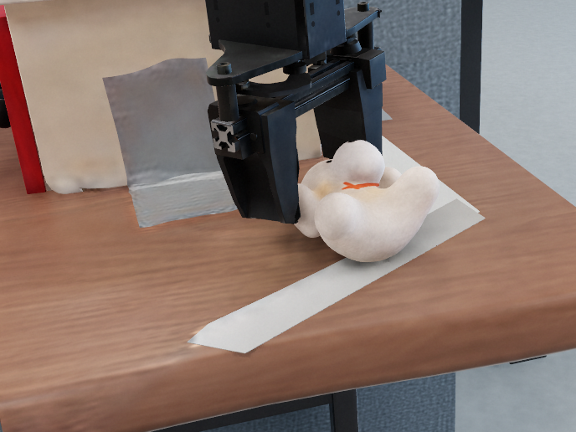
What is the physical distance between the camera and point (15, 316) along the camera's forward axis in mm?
302

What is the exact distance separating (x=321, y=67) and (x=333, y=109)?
0.022 metres

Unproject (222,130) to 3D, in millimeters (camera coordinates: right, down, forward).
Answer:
(-23, -30, 287)

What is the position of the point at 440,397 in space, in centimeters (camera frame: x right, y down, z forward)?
(15.6, 18.5, 82.9)

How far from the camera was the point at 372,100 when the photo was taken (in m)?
0.342

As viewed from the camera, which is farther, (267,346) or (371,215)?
(371,215)

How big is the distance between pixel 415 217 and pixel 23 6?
195 mm

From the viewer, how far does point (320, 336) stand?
0.275 meters

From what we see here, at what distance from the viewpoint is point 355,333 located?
0.276 m

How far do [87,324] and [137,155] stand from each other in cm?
12.6

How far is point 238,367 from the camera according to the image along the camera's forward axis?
270 mm

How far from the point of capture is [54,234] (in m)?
0.364

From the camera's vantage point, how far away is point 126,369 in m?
0.267

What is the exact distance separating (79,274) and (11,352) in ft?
0.177

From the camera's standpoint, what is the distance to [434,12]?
660mm

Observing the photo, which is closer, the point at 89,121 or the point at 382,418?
the point at 89,121

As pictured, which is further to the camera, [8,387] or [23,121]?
[23,121]
